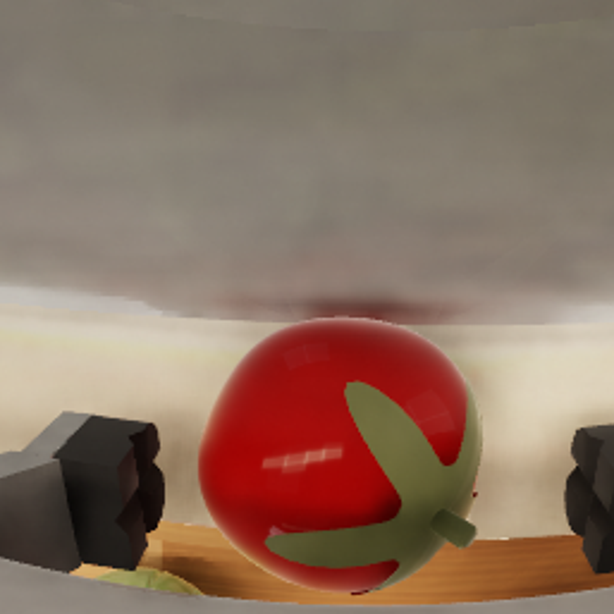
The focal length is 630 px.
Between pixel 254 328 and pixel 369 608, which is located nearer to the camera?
pixel 369 608

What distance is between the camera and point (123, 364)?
0.12 m

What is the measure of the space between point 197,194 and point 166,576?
216 mm

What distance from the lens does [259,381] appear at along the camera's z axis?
0.08m

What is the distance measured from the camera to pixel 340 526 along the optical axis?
74 mm

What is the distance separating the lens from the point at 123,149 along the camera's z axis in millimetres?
27

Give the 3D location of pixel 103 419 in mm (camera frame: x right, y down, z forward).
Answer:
(-30, 18, 91)

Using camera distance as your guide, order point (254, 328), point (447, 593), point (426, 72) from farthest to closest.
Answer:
1. point (447, 593)
2. point (254, 328)
3. point (426, 72)

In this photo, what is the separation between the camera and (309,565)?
75 millimetres

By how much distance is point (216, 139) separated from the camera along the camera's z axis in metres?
0.03

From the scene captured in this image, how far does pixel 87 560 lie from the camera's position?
3.26 inches

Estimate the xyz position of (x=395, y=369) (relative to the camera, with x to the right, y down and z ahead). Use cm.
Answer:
(1.1, 0.8, 7.9)

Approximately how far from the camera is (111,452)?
0.08m

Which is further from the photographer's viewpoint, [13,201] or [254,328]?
[254,328]

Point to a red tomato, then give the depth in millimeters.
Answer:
(290, 483), 74 millimeters

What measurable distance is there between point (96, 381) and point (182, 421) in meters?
0.02

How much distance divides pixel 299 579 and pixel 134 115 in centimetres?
7.3
